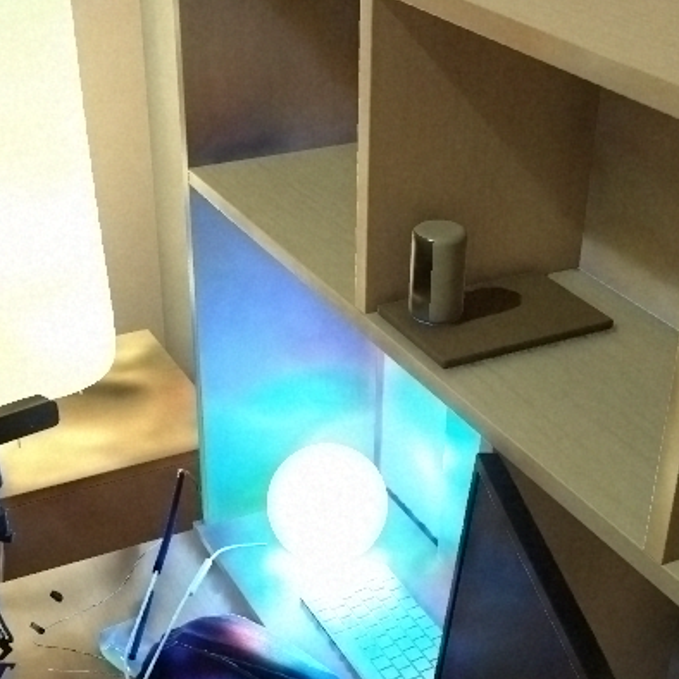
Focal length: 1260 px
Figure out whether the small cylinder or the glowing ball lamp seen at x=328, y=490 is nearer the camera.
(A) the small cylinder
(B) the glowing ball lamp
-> (A)
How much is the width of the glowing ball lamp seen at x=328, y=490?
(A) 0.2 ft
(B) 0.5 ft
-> (B)
